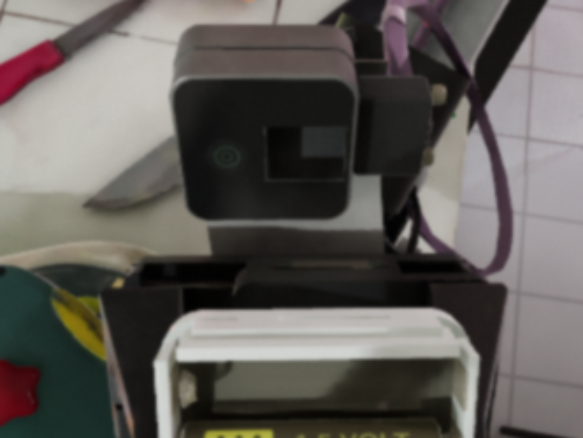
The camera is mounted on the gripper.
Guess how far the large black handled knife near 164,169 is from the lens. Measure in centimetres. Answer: 47 cm.
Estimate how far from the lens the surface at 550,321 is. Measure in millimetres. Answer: Around 1592 mm.
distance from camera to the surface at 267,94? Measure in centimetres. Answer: About 14 cm.
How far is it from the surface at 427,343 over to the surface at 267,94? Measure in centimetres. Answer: It comes to 7 cm.
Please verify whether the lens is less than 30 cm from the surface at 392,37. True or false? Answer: true
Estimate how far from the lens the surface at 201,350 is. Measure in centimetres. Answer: Looks like 10 cm.
